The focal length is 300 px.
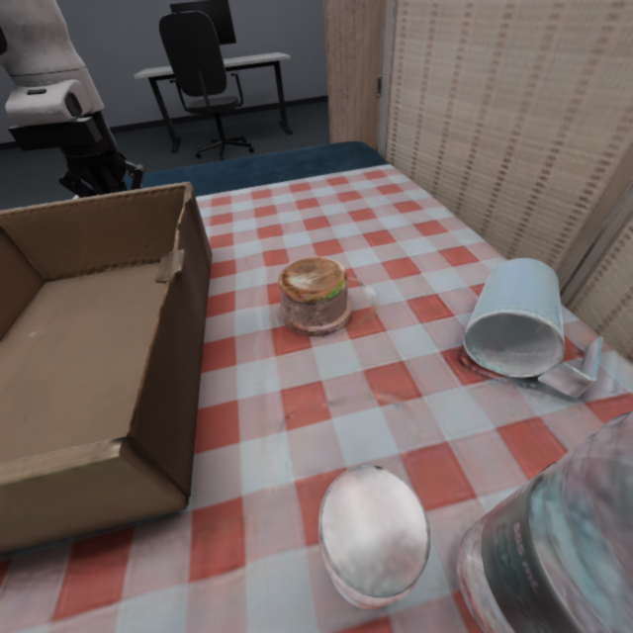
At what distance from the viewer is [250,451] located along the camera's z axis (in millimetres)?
243

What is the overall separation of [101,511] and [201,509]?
2.42 inches

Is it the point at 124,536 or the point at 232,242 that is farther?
the point at 232,242

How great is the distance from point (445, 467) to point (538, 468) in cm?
6.6

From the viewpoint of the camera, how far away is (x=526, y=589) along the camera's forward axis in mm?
107

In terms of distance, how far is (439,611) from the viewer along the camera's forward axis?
17.0 centimetres

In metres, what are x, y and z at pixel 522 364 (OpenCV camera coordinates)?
(0.186, 0.043, 0.270)

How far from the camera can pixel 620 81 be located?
1.275ft

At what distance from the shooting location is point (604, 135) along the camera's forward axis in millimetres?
423

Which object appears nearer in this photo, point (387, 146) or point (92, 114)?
point (92, 114)

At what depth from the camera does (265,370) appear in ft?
0.979

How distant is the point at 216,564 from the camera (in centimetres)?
19.3

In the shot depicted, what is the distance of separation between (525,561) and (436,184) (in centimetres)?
70.6

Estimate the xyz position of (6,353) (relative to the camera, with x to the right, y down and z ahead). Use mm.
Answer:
(-354, 42, 340)

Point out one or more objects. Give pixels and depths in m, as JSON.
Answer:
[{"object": "light blue mug", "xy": [519, 290], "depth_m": 0.253}, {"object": "jar", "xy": [326, 323], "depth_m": 0.321}]

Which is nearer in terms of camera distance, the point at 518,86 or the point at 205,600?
the point at 205,600

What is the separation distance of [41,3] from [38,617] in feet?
1.914

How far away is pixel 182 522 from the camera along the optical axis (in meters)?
0.211
